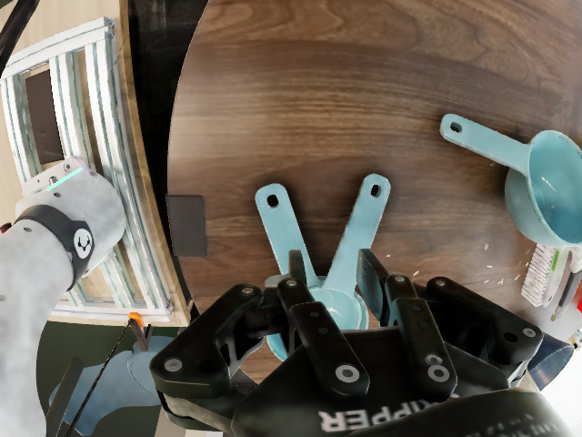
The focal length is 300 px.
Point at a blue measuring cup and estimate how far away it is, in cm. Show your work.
Pixel: (280, 241)
Edge pixels: (271, 245), (299, 232)
Apparent size = √((299 − 271)² + (245 − 232)²) = 31 px
Physical size ≈ 2.1 cm
Depth = focal length × physical size / apparent size = 300 × 2.1 / 31 = 20.3 cm
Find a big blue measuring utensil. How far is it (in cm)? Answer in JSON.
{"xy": [555, 223], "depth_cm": 19.0}
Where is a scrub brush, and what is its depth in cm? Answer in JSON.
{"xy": [546, 291], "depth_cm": 24.1}
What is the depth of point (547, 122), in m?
0.187
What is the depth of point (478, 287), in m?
0.263
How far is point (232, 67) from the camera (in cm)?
16.4
